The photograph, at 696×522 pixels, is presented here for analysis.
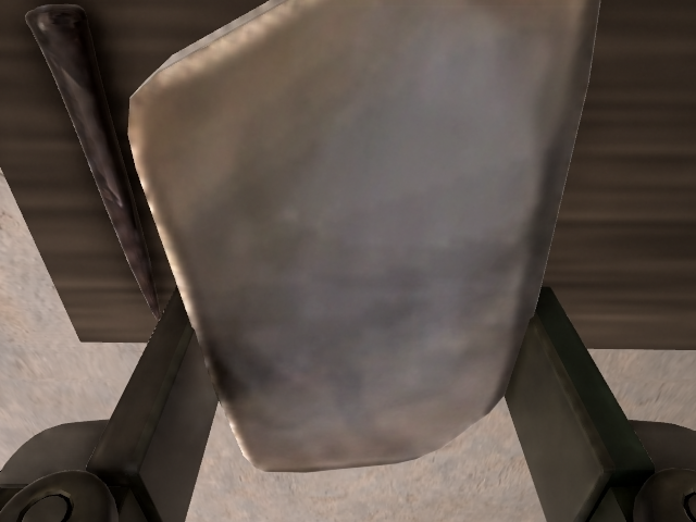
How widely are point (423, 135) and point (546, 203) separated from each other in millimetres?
21

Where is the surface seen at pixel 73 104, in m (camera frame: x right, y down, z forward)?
(-0.071, -0.040, 0.122)

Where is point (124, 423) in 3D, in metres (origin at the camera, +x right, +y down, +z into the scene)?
(-0.029, 0.021, 0.062)

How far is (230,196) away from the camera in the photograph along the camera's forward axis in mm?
62

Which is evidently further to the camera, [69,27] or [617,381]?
[617,381]

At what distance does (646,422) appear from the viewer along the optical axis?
66 mm

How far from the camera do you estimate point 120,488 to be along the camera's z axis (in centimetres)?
5.8

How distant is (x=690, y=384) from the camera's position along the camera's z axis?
68.4 cm

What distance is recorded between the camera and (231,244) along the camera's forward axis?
0.07 meters

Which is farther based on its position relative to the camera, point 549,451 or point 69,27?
point 69,27

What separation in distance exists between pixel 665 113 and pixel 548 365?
99 millimetres

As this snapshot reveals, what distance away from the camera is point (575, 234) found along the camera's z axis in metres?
0.15

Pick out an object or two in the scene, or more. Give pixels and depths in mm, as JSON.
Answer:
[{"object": "grey whetstone", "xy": [406, 128], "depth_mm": 58}, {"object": "dark chisel", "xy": [108, 169], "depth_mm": 134}]

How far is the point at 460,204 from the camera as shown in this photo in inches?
2.56

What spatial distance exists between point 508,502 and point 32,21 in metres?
0.99

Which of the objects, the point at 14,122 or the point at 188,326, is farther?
the point at 14,122

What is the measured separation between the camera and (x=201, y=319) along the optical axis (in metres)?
0.07

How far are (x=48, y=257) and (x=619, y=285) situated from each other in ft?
0.65
